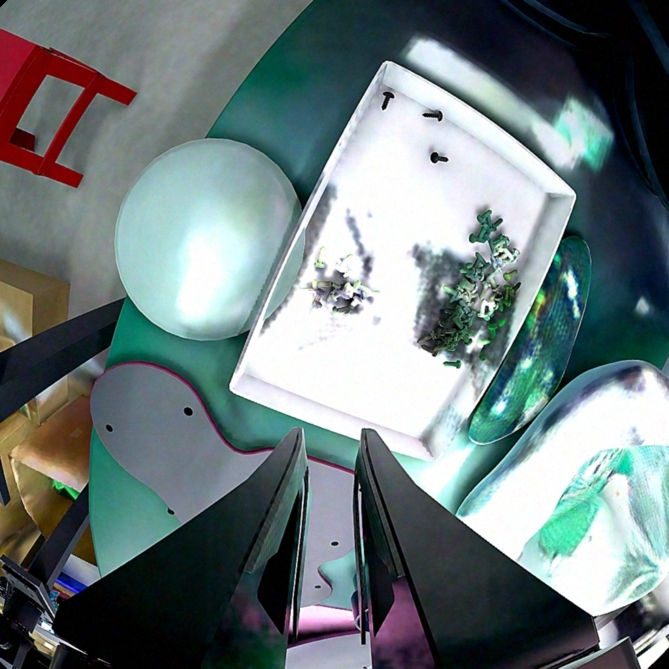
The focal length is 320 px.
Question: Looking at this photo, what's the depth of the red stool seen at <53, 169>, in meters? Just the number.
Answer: 0.587

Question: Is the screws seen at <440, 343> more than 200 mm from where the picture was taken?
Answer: no

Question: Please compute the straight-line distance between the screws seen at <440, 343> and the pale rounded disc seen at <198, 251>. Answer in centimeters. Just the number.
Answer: 11.8

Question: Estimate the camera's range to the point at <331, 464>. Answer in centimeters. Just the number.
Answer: 17.1

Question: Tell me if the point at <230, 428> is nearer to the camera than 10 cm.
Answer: no

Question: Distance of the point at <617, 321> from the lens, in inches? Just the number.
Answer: 6.6

